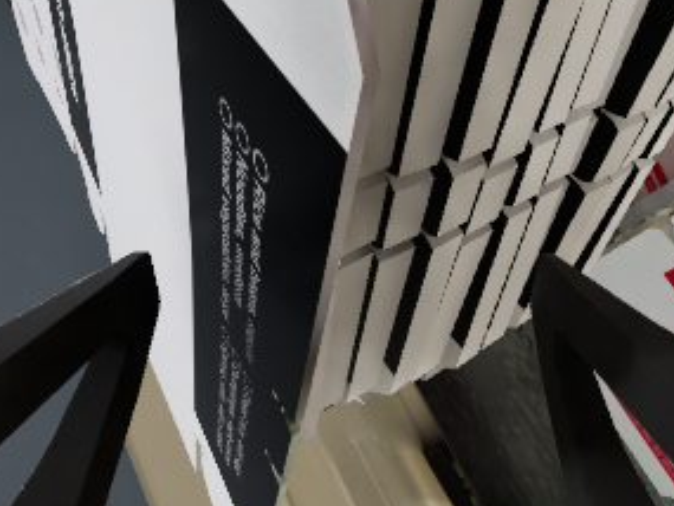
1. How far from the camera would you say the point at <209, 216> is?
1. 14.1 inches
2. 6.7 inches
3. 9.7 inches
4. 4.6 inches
4. 4.6 inches
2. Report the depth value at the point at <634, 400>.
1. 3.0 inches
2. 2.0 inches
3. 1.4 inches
1. 3.0 inches
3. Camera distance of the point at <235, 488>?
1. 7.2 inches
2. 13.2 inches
1. 7.2 inches
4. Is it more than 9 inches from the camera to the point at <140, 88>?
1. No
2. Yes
1. No
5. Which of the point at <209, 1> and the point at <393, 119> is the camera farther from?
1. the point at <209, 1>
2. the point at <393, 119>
2. the point at <393, 119>
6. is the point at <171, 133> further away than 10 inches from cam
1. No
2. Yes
1. No
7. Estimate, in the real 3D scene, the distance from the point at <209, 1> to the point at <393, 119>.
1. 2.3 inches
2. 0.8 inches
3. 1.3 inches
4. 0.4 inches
1. 2.3 inches
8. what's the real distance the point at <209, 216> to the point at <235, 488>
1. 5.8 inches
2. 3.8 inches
2. 3.8 inches
